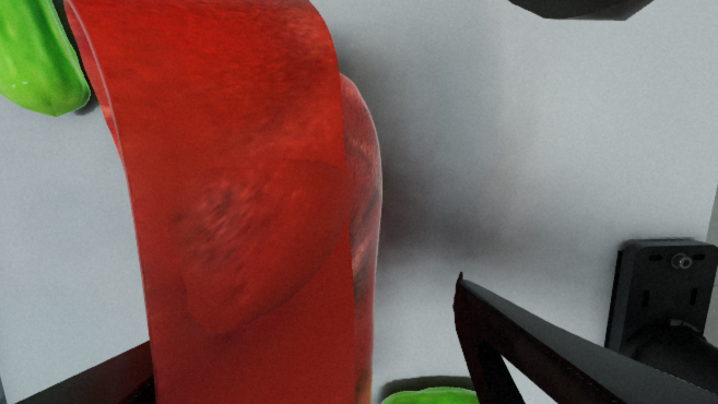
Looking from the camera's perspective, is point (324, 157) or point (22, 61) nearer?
point (324, 157)

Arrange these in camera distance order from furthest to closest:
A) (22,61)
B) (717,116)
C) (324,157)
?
(717,116)
(22,61)
(324,157)

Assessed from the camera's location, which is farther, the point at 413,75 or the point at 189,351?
the point at 413,75

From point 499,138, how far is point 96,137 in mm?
312

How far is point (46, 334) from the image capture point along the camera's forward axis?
0.844 ft

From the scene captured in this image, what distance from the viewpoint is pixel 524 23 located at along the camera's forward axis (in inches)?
8.93

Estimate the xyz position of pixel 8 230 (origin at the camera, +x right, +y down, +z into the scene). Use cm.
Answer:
(-28.3, 2.3, 23.7)

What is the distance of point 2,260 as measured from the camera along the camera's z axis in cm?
24.2

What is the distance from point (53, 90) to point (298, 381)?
24.5 centimetres

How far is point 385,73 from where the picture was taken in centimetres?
22.8

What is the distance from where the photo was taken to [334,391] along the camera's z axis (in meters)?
0.072

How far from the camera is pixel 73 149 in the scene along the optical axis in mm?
227

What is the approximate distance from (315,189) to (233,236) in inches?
0.76

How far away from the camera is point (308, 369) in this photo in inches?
2.52

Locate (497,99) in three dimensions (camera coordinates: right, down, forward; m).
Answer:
(0.106, -0.079, 0.237)

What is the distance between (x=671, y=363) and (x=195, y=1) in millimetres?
357

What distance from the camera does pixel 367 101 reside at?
23.2cm
